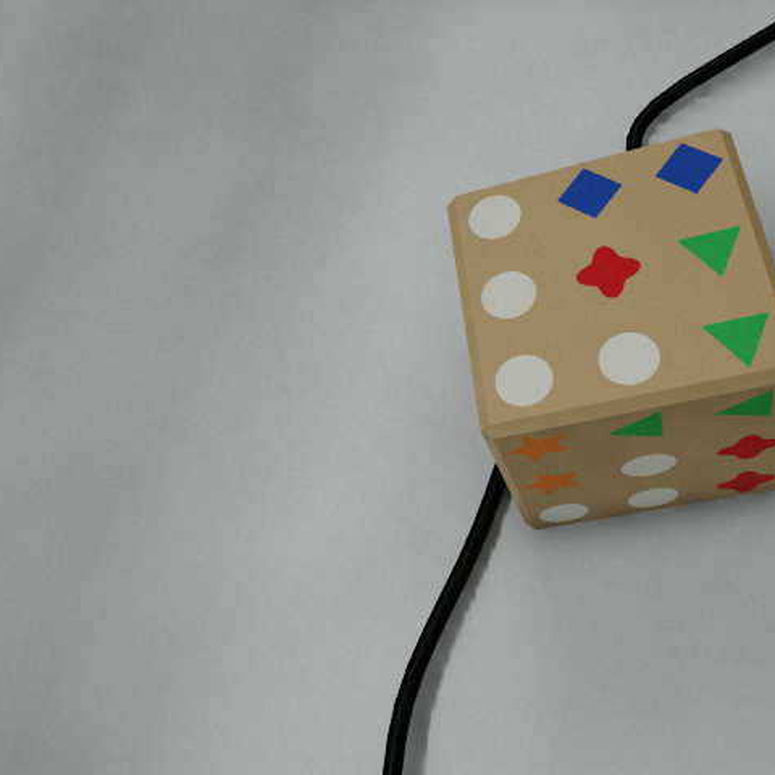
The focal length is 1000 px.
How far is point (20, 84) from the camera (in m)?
0.374
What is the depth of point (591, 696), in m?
0.214
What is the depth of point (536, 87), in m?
0.293
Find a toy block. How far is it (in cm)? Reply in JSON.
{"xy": [664, 251], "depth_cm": 19.1}
